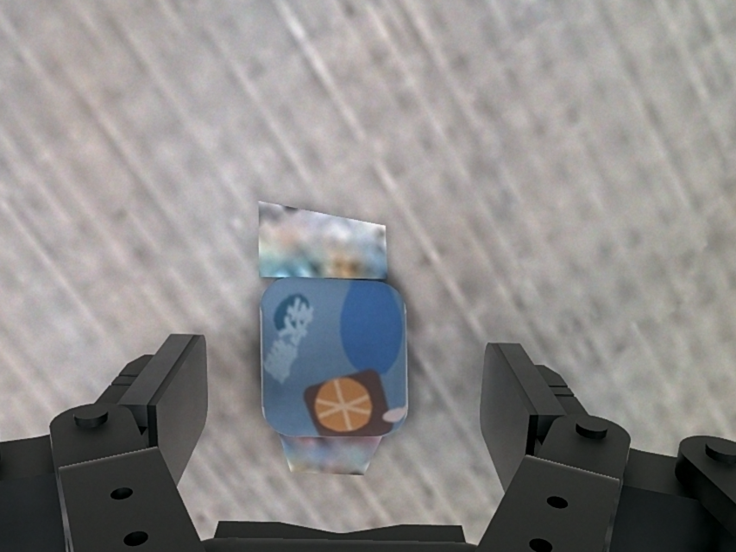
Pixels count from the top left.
- does the point at (517, 234) exceed 270 mm in distance from the camera
- No.
- At what distance from the camera does the point at (682, 13) appear?
- Roughly 150 mm from the viewpoint.
- Can you tell how much farther the camera is from the point at (300, 134) than from the point at (662, 509)?
- It's 55 mm deeper.
- For my depth test, please say which of the small blue packet at pixel (333, 425) and the point at (498, 431) is the farther object.
- Looks like the small blue packet at pixel (333, 425).
- How far from the camera would you say the point at (718, 274) is?
- 167 mm from the camera.
